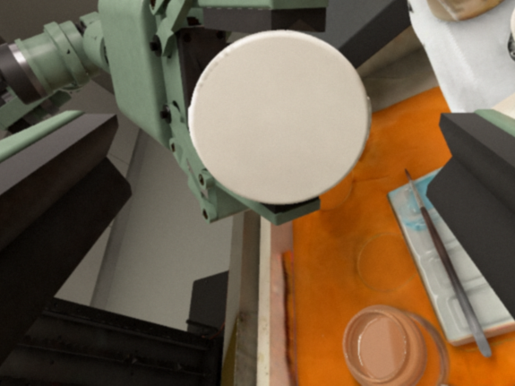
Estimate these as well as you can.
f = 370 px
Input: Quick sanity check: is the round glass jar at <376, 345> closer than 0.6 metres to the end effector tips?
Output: yes
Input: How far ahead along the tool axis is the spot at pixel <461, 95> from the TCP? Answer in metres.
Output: The approach depth from the fingertips to the spot at pixel <461, 95> is about 0.151 metres.
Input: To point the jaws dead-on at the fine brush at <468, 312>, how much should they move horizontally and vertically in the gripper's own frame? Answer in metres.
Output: The horizontal and vertical correction to target the fine brush is 0.159 metres to the right and 0.205 metres down.
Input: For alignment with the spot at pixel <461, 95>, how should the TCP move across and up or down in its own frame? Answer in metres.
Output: The sideways and vertical offset from the gripper's axis to the spot at pixel <461, 95> is 0.119 metres to the right and 0.024 metres down.
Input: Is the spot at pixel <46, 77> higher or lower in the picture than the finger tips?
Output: The spot at pixel <46, 77> is higher in the picture.
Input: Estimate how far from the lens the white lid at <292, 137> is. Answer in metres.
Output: From the lens, the white lid at <292, 137> is about 0.121 metres away.
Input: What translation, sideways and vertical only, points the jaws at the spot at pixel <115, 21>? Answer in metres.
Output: The sideways and vertical offset from the gripper's axis to the spot at pixel <115, 21> is 0.101 metres to the left and 0.021 metres up.
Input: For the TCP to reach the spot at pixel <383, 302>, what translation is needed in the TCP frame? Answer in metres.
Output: I can touch the spot at pixel <383, 302> with my fingertips by moving 0.109 metres to the right, 0.254 metres down and 0.202 metres forward.
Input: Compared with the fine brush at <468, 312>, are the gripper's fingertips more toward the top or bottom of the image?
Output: The gripper's fingertips are closer to the top edge than the fine brush at <468, 312>.
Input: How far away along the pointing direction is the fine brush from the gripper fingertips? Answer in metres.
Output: Projected onto the approach axis, the distance from the fingertips to the fine brush comes to 0.142 metres.
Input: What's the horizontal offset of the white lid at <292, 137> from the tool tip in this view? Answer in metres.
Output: Centering the tool tip on the white lid at <292, 137> calls for a sideways translation of 0.004 metres to the right.
